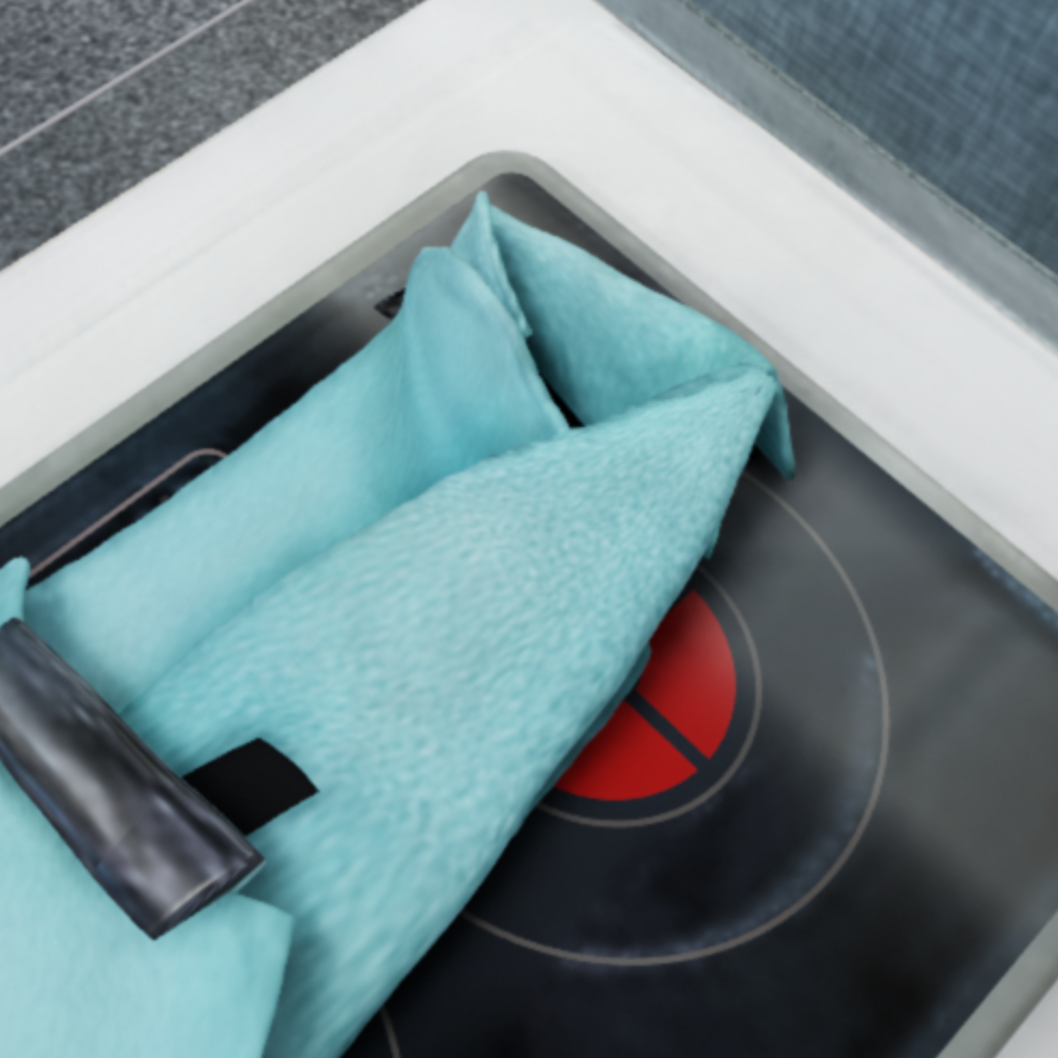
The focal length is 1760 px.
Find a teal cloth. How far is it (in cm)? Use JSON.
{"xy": [256, 855], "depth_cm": 27.4}
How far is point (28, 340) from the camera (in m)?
0.368
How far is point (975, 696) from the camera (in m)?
0.328
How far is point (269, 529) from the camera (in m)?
0.335
